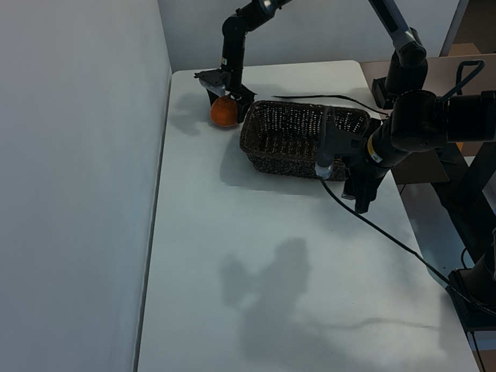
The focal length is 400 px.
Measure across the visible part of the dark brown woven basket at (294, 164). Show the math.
True span ≈ 19.2 cm
Edge pixels: (278, 174), (285, 101)
Span in pixels = √((285 - 278)² + (174 - 101)²) = 73 px
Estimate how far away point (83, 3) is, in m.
0.598
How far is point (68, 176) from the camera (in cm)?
51.3
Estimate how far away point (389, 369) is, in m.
0.701
